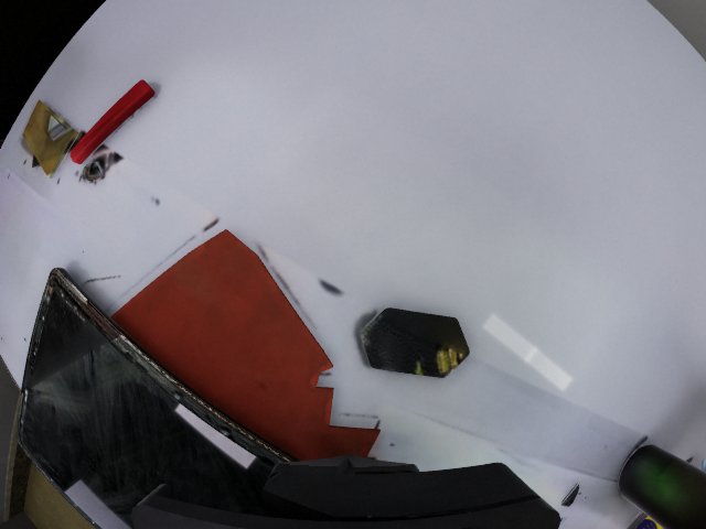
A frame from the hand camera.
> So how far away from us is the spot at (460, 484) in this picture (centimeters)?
7.2
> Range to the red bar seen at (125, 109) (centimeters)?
16.1
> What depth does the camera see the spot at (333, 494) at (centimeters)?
7.3
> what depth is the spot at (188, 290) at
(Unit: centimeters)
15.8
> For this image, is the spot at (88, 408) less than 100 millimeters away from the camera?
No
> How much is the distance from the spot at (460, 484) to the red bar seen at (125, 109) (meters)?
0.247
